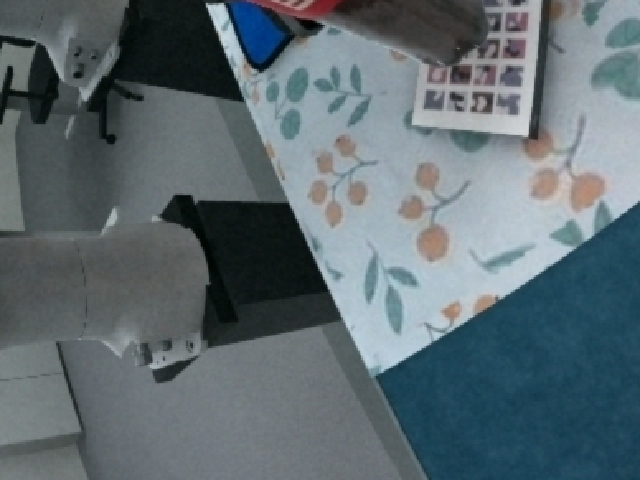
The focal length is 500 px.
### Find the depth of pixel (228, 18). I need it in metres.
~0.550 m

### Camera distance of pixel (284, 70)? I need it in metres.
~0.480 m

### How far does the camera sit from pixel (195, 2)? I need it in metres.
~0.850 m

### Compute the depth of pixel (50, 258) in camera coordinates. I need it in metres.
~0.446 m

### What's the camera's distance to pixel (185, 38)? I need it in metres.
~0.803 m

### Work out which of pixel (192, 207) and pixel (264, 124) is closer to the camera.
pixel (264, 124)

